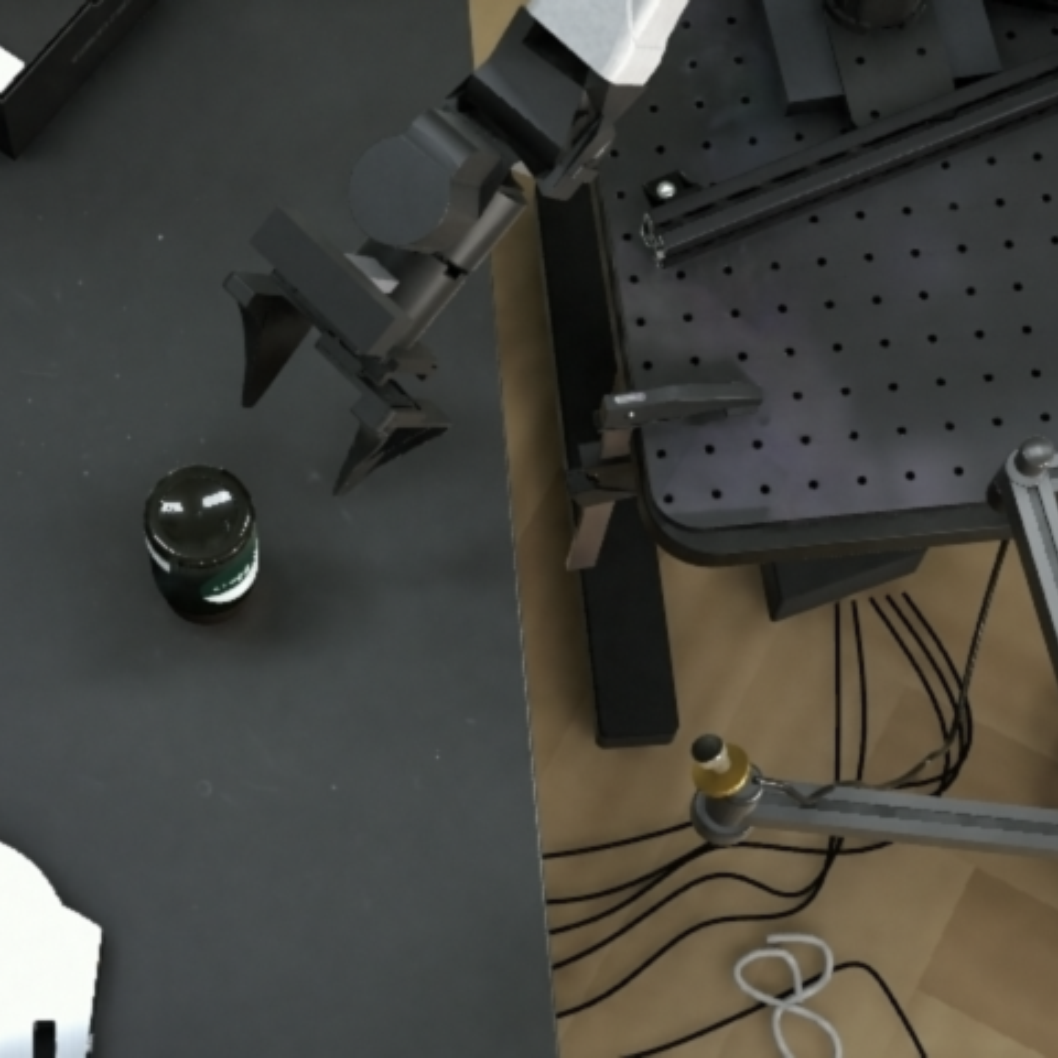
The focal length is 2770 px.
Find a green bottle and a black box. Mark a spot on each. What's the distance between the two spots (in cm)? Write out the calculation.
Green bottle: at (199, 571), depth ≈ 157.2 cm
Black box: at (34, 113), depth ≈ 177.0 cm
Offset across the image ≈ 31.2 cm
Depth offset = 177.0 − 157.2 = 19.8 cm
Total distance = √(offset across the image² + depth offset²) = √(31.2² + 19.8²) = 37.0 cm
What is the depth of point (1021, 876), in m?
2.360
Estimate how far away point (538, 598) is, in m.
2.457
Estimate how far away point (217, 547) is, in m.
1.566
